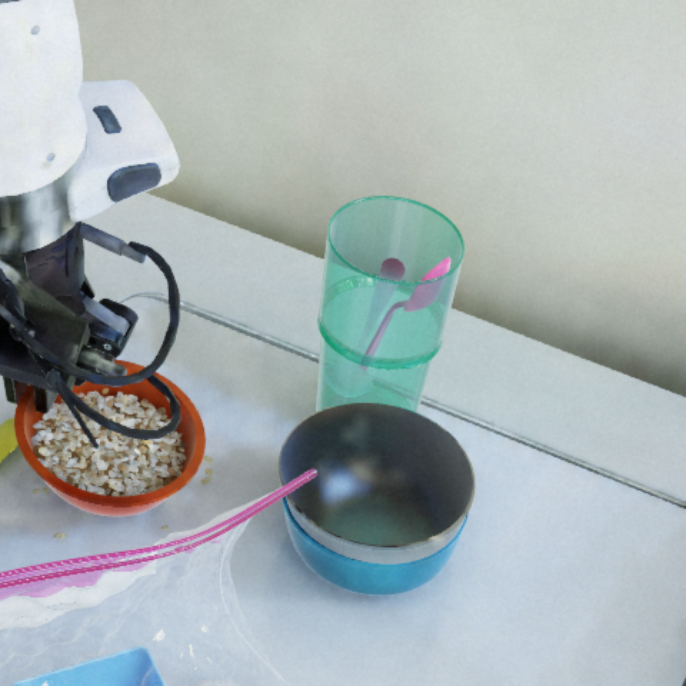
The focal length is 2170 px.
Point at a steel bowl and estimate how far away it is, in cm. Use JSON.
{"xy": [419, 470], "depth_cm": 128.6}
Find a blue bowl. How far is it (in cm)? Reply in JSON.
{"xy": [372, 575], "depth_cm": 121.4}
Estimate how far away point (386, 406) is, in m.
1.28
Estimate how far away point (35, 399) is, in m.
1.27
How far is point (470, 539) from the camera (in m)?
1.28
